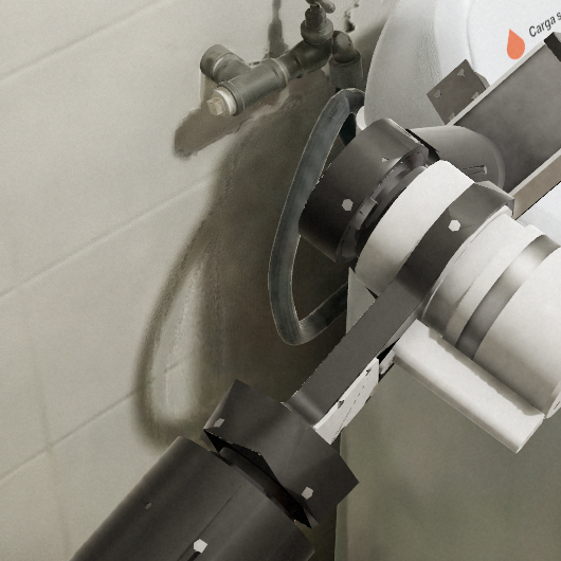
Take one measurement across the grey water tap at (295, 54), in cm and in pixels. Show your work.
True size ~ 12.3 cm
Endpoints: (207, 76), (353, 41)
Size in pixels = sqrt((353 - 207)**2 + (76 - 41)**2) = 150 px
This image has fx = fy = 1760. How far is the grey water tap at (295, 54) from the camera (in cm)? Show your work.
Depth = focal length * true size / size in pixels = 1760 * 12.3 / 150 = 144.3 cm
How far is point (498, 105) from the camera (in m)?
0.776
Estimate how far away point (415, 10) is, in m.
1.237
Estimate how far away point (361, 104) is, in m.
1.332
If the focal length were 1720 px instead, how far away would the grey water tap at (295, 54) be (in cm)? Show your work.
Depth = focal length * true size / size in pixels = 1720 * 12.3 / 150 = 141.0 cm
